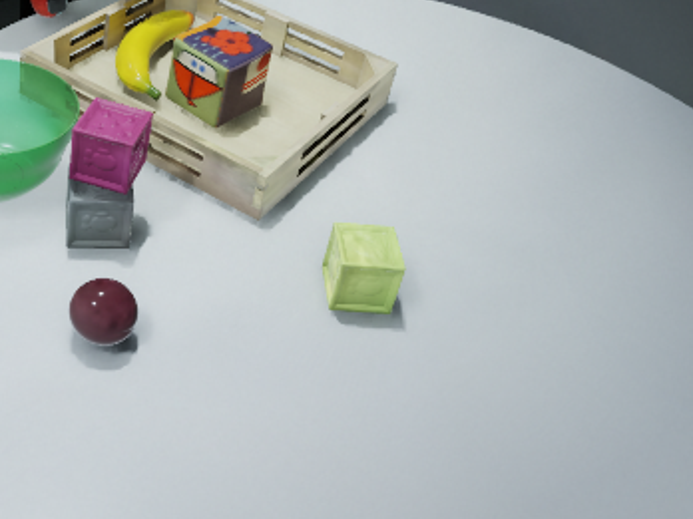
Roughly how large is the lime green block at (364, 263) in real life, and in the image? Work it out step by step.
Actual size ~ 7.4 cm
Edges: (361, 311), (367, 225)
Apparent size = sqrt((367 - 361)**2 + (311 - 225)**2) = 86 px
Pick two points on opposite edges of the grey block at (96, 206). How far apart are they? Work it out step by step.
Actual size ~ 5.6 cm
Edges: (66, 206), (133, 206)
Apparent size = 133 - 66 = 67 px
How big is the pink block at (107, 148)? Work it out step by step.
Actual size ~ 7.4 cm
Edges: (97, 186), (120, 103)
Apparent size = sqrt((120 - 97)**2 + (186 - 103)**2) = 86 px
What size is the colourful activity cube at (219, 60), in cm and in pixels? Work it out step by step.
Actual size ~ 11.5 cm
Edges: (207, 124), (228, 19)
Apparent size = sqrt((228 - 207)**2 + (124 - 19)**2) = 107 px
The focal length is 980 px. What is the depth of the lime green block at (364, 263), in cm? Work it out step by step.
Distance from the camera = focal length * actual size / apparent size = 980 * 7.4 / 86 = 84.3 cm
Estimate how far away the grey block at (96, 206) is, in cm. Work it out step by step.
Distance from the camera = focal length * actual size / apparent size = 980 * 5.6 / 67 = 81.9 cm
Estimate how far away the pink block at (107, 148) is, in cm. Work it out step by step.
Distance from the camera = focal length * actual size / apparent size = 980 * 7.4 / 86 = 84.3 cm
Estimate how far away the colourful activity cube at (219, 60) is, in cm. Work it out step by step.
Distance from the camera = focal length * actual size / apparent size = 980 * 11.5 / 107 = 105.3 cm
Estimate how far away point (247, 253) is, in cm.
87.2
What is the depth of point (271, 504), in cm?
66.7
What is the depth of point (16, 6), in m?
2.668
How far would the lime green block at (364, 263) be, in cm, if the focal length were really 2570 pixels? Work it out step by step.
Distance from the camera = focal length * actual size / apparent size = 2570 * 7.4 / 86 = 221.1 cm
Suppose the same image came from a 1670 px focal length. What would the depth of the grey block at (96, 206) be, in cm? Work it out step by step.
Distance from the camera = focal length * actual size / apparent size = 1670 * 5.6 / 67 = 139.6 cm
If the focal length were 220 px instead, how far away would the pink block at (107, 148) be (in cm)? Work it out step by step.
Distance from the camera = focal length * actual size / apparent size = 220 * 7.4 / 86 = 18.9 cm
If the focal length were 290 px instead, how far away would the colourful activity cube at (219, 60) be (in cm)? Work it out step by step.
Distance from the camera = focal length * actual size / apparent size = 290 * 11.5 / 107 = 31.2 cm
